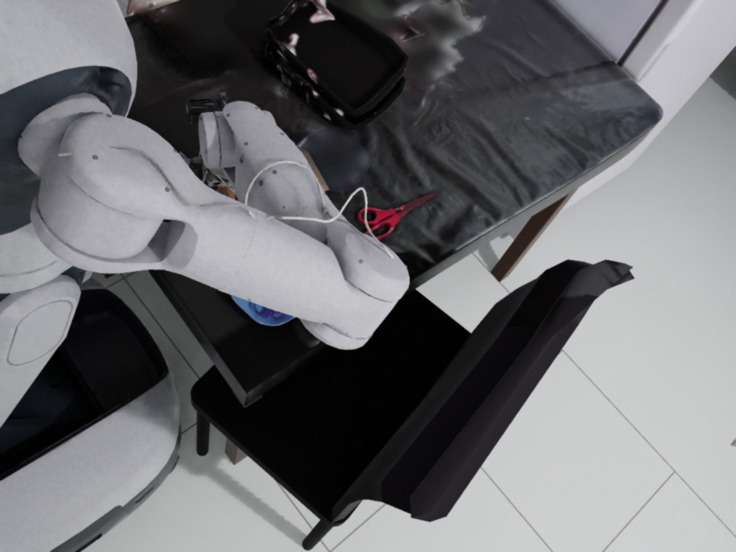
1. Estimate depth: the red scissors at pixel (385, 215). [feet] No need to be exact.
4 feet
2. Estimate depth: the black container at pixel (330, 70). [feet] No need to be exact.
5 feet
3. Estimate depth: the spot at pixel (159, 150). [feet] No need to be exact.
2 feet
4. Estimate depth: the spot at pixel (242, 130). [feet] No need to be exact.
3 feet
